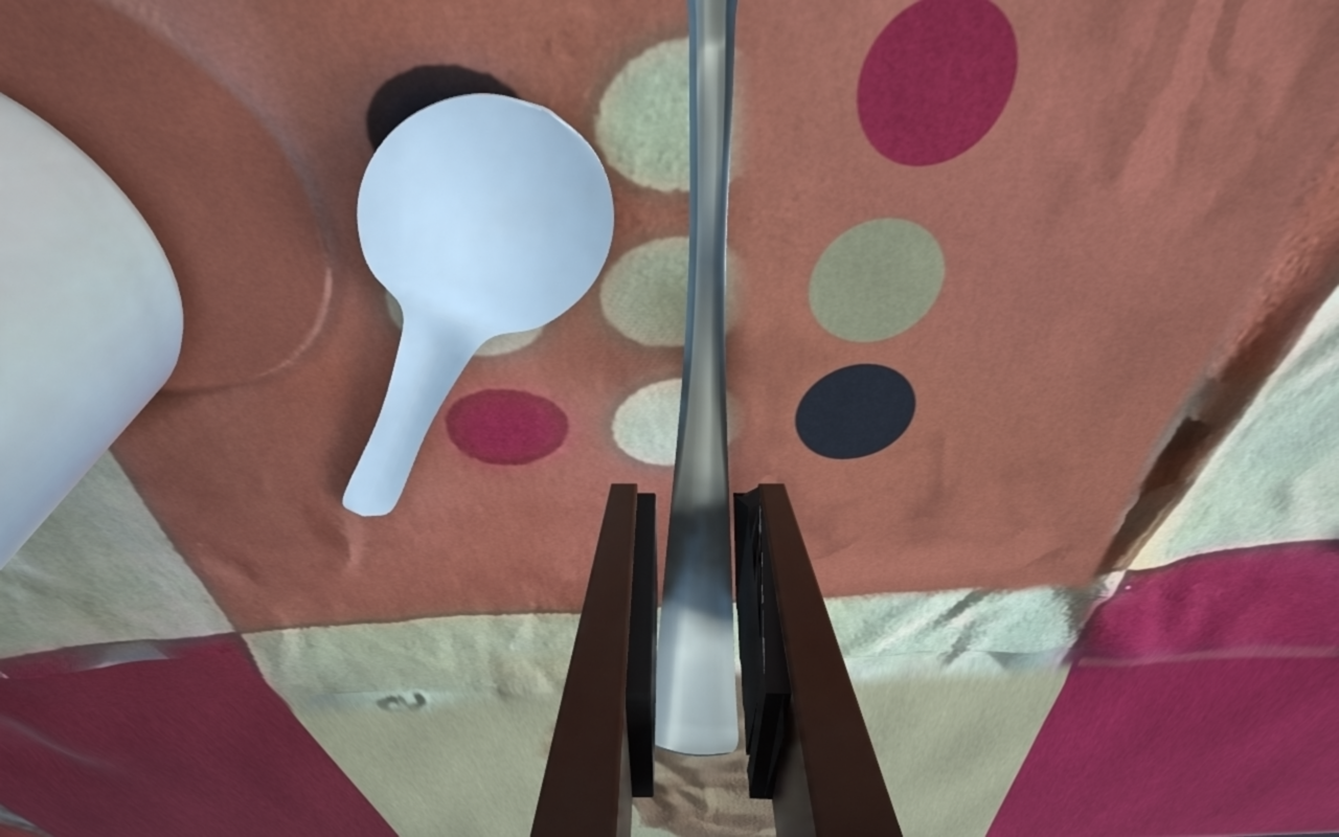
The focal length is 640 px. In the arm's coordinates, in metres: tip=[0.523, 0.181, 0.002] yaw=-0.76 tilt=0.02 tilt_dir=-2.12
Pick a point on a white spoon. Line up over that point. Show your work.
White spoon: pixel (495, 197)
Spot straight below the gripper: (684, 311)
Error right in the image ≈ -0.045 m
Error up in the image ≈ 0.033 m
Image right, in the arm's axes = (cos(yaw), sin(yaw)) = (cos(-0.76), sin(-0.76)) = (0.725, -0.689)
Image up, in the arm's axes = (-sin(yaw), cos(yaw)) = (0.689, 0.725)
Move = error right × image right + error up × image up = -0.045 × (0.725, -0.689) + 0.033 × (0.689, 0.725) = (-0.010, 0.055) m
Target = tip + move = (0.523, 0.181) + (-0.010, 0.055) = (0.513, 0.236) m
Length of the move = √((-0.010)² + 0.055²) = 0.056 m
Lined up to begin with (within 0.02 m)? 0.056 ≥ 0.02, so no
